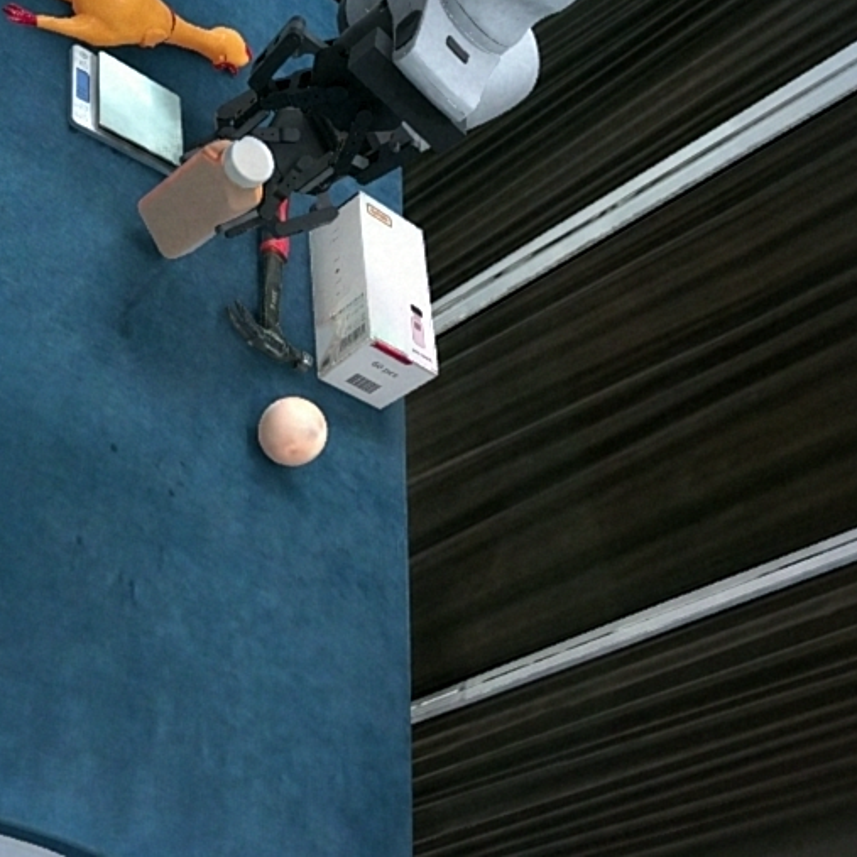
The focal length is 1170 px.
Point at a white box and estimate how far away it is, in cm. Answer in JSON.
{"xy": [362, 240], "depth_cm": 123.9}
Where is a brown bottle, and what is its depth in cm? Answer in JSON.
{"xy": [178, 203], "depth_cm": 102.3}
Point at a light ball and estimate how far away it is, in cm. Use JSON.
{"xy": [301, 433], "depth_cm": 105.6}
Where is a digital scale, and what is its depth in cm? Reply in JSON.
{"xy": [109, 103], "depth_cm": 112.0}
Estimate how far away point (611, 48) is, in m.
1.50
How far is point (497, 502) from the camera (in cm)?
134.3
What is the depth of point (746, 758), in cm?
89.9
